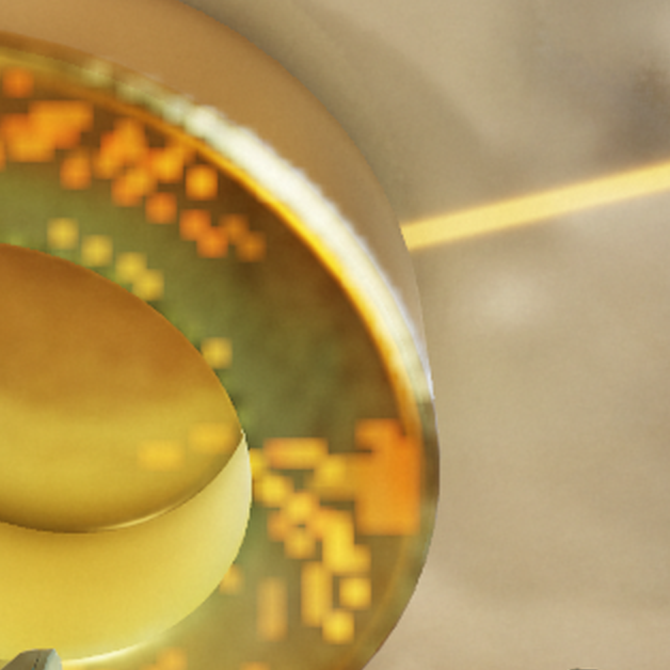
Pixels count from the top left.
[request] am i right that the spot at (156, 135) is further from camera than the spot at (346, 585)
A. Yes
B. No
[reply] B
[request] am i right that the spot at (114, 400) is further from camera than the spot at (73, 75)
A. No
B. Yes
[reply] B
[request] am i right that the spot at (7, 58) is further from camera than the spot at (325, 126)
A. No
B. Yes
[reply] A
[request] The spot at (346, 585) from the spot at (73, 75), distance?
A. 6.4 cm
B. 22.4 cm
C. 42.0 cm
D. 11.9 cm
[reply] A
